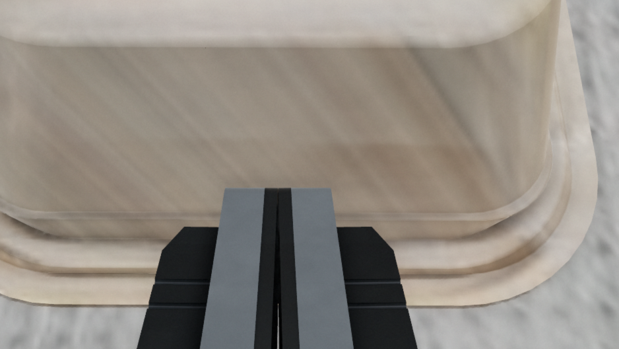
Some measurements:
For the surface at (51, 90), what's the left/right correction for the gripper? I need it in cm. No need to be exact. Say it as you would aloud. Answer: left three centimetres
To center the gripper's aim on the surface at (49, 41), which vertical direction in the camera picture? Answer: up
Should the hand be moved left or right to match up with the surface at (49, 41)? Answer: left
